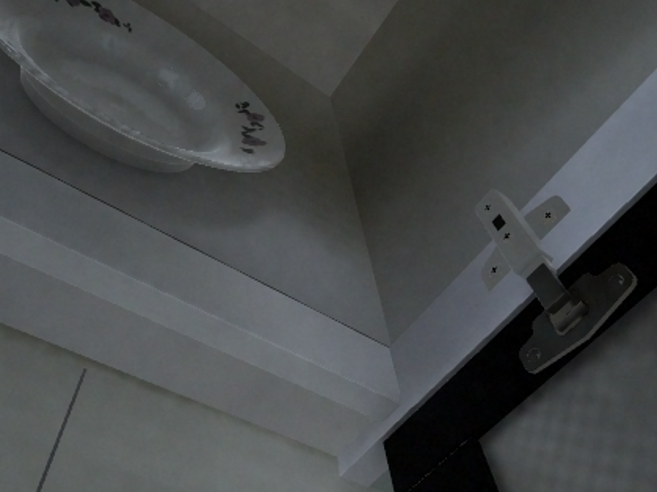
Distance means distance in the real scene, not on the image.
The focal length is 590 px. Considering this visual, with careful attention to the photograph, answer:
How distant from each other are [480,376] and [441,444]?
0.039 m

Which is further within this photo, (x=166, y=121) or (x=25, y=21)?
(x=166, y=121)

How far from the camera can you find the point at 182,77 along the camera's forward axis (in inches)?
17.30

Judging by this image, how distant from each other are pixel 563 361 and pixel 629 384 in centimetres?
3.2

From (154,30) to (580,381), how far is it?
379 mm

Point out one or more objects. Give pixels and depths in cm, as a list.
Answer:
- white plate [176, 85]: 43.8 cm

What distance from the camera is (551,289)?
0.867 feet

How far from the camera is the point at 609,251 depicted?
0.852 feet

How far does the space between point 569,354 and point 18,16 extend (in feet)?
1.144

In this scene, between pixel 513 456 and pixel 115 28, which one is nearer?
pixel 513 456

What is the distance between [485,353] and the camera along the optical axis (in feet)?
0.969

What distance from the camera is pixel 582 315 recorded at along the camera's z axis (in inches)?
10.03

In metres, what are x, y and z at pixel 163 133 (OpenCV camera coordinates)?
(-0.108, -0.074, 0.392)

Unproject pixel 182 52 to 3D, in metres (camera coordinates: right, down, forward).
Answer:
(-0.110, -0.146, 0.452)

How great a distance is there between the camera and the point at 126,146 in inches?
13.12

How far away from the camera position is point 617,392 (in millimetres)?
231

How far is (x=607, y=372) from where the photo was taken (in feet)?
0.784

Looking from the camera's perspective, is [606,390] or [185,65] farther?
[185,65]
